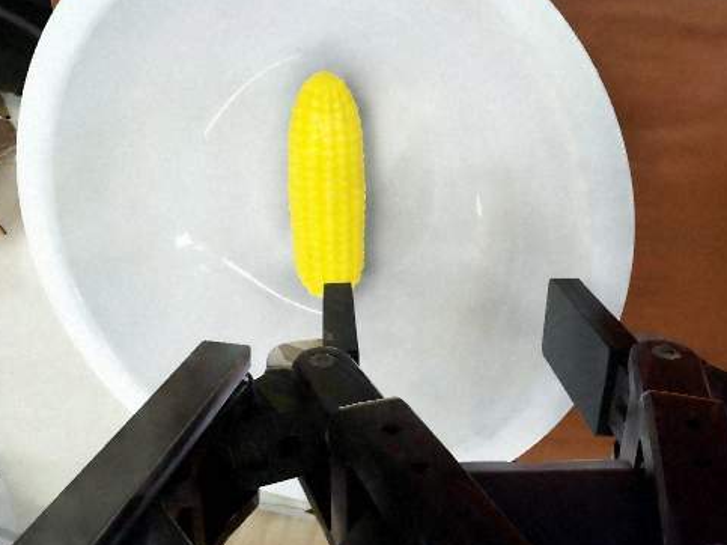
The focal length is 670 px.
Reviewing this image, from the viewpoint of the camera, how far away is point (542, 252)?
0.764 feet

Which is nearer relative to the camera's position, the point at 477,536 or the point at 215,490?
the point at 477,536

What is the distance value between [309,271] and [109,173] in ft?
0.29

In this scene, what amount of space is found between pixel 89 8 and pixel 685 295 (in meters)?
0.23

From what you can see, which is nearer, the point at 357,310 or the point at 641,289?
the point at 641,289

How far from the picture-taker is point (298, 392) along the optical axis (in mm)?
120

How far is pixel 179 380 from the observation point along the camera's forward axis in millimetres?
109

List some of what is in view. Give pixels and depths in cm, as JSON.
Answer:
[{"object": "yellow toy corn", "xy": [330, 158], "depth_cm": 24.4}]

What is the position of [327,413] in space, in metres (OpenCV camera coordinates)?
(-0.006, 0.023, 0.107)

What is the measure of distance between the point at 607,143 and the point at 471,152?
0.258 feet

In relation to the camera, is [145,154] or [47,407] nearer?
[145,154]

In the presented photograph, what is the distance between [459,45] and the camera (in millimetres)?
225

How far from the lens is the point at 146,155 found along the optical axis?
268 millimetres

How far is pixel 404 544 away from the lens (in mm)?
82

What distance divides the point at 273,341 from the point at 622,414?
0.18 m

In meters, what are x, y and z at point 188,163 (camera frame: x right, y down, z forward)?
(-0.074, -0.046, 0.281)

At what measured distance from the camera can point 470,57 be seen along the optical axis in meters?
0.23

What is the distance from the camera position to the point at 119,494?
0.274ft
